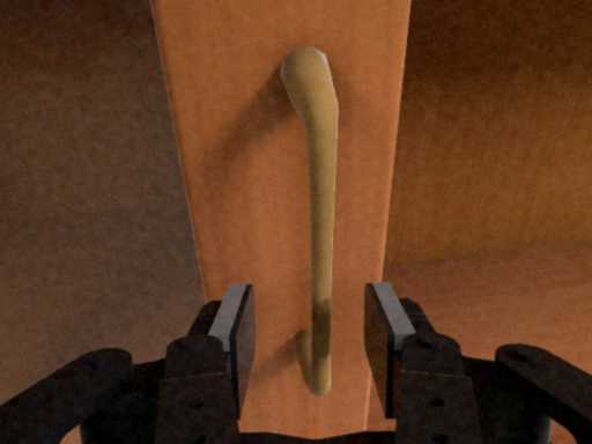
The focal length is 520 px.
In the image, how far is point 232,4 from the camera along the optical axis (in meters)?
0.129

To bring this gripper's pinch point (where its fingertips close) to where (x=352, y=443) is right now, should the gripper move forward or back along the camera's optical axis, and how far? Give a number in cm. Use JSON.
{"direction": "back", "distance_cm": 6.9}

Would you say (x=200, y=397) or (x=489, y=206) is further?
(x=489, y=206)

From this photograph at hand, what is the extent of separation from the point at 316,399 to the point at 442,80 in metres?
0.348

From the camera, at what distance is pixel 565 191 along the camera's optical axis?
588mm

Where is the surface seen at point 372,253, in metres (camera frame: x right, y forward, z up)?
(0.028, 0.187, -0.011)

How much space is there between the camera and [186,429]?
7.7 cm

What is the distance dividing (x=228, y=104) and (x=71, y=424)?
0.089m

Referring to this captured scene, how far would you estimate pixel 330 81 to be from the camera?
0.428 ft

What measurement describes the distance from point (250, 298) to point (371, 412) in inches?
14.08

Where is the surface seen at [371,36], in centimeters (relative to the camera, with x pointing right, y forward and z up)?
(2.0, 13.9, 4.9)

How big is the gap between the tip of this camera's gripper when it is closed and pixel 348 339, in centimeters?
6.7

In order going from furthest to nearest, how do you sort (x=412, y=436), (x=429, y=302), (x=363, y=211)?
(x=429, y=302)
(x=363, y=211)
(x=412, y=436)

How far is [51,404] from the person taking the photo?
0.092 meters

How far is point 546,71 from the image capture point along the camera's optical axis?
492 millimetres

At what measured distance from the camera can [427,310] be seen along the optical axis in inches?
21.92

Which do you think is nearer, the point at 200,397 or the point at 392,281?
the point at 200,397

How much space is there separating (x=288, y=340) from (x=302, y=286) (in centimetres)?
3.0

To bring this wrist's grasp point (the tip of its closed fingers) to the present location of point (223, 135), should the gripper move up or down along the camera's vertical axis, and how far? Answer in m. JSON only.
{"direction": "up", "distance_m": 0.054}

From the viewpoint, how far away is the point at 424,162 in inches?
21.07

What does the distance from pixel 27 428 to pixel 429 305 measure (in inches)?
20.28

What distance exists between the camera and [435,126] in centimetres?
51.1

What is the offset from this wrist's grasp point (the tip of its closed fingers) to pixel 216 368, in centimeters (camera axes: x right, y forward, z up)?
(-2.0, -4.9, 0.0)

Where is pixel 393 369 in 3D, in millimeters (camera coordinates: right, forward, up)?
(23, 121, -34)

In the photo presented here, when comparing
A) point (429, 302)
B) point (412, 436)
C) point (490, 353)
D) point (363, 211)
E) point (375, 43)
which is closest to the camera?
point (412, 436)

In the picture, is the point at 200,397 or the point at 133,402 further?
the point at 133,402

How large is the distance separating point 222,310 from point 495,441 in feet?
0.227
